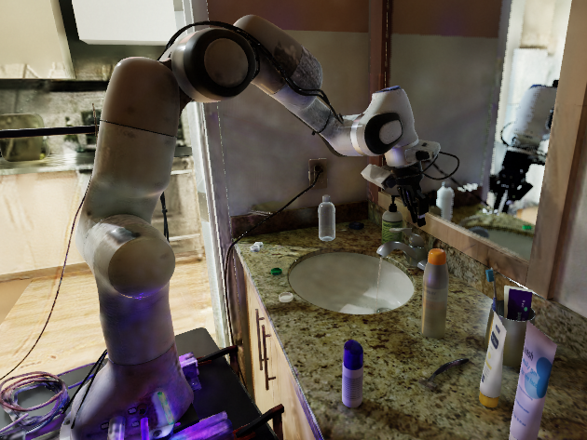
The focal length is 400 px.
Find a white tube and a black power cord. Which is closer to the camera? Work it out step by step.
White tube: at (489, 381), depth ≈ 65.8 cm
Black power cord: at (319, 167), depth ≈ 147.2 cm
Depths: 65.8 < 147.2
Closer: white tube
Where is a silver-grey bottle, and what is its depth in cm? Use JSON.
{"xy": [441, 275], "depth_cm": 81.2}
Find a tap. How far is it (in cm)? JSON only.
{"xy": [419, 261], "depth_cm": 119.9}
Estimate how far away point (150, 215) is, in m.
0.689
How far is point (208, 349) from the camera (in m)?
1.020
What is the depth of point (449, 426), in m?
0.641
